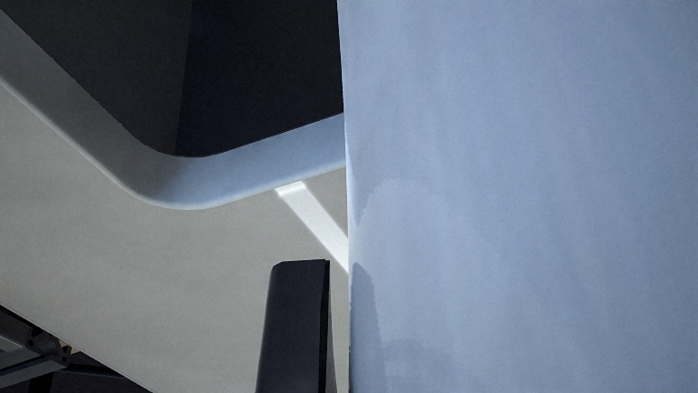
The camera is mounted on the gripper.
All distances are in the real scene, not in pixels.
**Question:** how far apart the point at 1,342 and the point at 205,123
Tell me briefly.
**Answer:** Close to 0.288 meters.

**Question:** Find which of the point at 574,164 and the point at 205,123 lies farther from the camera. Tell me briefly.
**Answer:** The farther one is the point at 205,123.

**Question:** Looking from the camera, how much further away is the point at 64,41 than the point at 600,138? Tell me briefly.
**Answer:** Approximately 0.172 meters.

**Question:** Please compare the point at 1,342 and the point at 370,157 and say which is nearer to the camera. Tell me briefly.
**Answer:** It's the point at 370,157.

**Question:** Please report the distance between the lens and the point at 46,380. Tell me briefly.
**Answer:** Roughly 0.611 meters from the viewpoint.

**Question:** what's the real distance the point at 64,41 to the point at 600,138
Tell me briefly.
**Answer:** I get 0.203 meters.

**Question:** The point at 370,157 to the point at 46,380, how far? Tell me briefly.
**Answer:** ~0.598 meters

